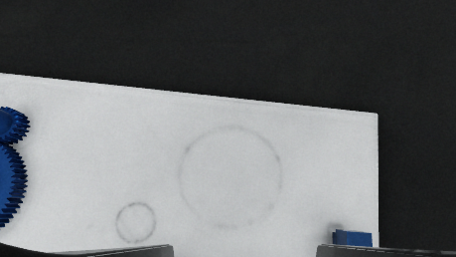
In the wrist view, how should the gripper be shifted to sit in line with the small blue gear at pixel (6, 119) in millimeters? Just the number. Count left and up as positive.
138, 30
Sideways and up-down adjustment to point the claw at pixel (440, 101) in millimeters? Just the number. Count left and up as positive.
-134, 34
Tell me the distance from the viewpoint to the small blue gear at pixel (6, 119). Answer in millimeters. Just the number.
159
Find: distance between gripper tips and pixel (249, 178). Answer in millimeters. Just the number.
65
